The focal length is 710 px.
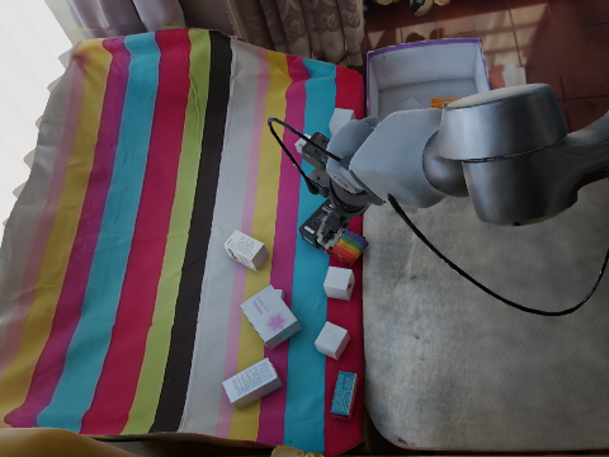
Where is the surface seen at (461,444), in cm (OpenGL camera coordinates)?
(24.2, -33.4, -110.3)

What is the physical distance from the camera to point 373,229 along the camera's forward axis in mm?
1278

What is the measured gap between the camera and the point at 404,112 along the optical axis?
0.834m

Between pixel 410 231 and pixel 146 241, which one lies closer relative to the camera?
pixel 410 231

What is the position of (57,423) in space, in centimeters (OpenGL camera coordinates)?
(-39.4, -31.1, -113.6)

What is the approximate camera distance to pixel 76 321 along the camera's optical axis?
1287 millimetres

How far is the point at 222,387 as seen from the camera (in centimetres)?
120.3

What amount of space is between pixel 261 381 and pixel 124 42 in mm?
773

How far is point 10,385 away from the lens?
116.8 cm

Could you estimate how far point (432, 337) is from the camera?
112.3 centimetres

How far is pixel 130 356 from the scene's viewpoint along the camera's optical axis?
4.116 feet

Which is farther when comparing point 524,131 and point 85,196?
point 85,196

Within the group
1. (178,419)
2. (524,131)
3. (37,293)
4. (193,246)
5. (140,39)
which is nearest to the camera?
(524,131)

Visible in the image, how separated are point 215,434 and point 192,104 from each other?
72.8 cm

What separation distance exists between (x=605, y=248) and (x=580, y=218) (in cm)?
6.2

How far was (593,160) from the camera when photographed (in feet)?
1.937

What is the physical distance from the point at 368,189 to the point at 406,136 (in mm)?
119
